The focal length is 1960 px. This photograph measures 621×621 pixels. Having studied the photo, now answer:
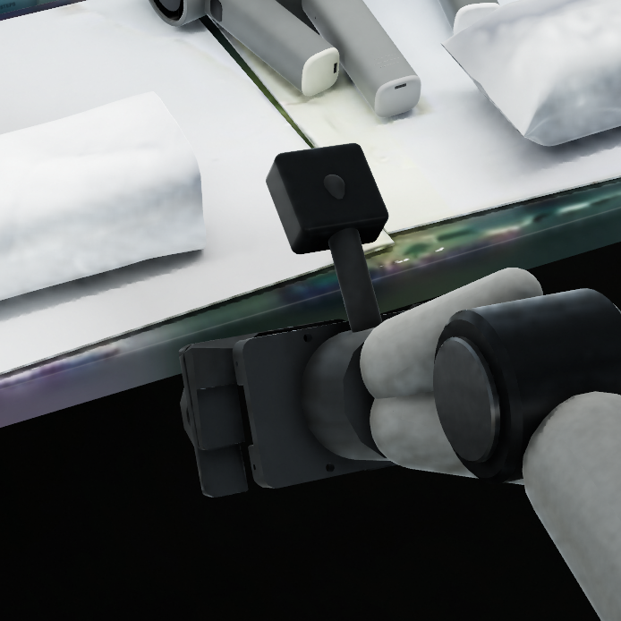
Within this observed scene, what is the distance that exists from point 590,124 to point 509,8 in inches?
3.50

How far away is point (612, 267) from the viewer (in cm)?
229.9

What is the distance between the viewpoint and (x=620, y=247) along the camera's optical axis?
7.633 feet

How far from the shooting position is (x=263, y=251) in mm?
1151

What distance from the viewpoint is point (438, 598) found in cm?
192.4

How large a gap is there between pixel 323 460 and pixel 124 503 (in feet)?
3.947

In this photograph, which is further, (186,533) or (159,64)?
(186,533)

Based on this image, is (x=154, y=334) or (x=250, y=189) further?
(x=250, y=189)

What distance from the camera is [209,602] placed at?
1.925 metres

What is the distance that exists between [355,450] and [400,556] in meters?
1.159

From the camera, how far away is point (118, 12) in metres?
1.352

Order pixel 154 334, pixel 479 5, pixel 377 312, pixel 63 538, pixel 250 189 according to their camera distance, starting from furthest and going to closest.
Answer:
pixel 63 538
pixel 479 5
pixel 250 189
pixel 154 334
pixel 377 312

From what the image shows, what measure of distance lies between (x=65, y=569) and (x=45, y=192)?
0.936 meters

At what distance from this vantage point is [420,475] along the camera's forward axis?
6.724 ft

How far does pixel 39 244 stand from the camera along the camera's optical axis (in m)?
1.097

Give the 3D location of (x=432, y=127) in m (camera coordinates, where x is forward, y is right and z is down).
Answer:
(1.242, 0.078, -0.116)

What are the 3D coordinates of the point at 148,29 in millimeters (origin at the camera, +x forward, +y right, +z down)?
(1335, -111, -193)
